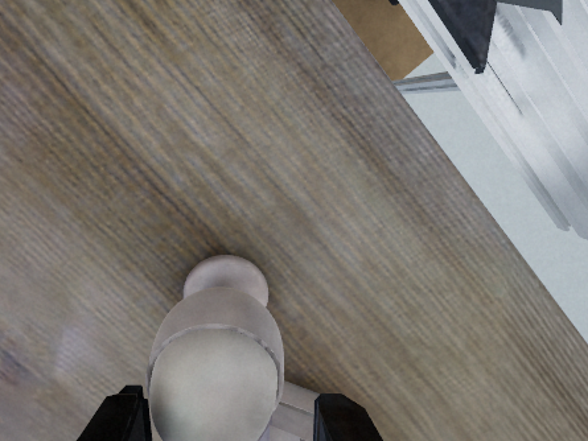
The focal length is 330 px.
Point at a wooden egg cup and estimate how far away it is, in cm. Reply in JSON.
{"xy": [213, 293], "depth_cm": 12.4}
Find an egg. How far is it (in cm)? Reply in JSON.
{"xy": [231, 408], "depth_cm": 9.4}
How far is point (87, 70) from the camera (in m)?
0.145
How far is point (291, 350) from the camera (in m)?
0.180
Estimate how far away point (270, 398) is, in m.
0.104
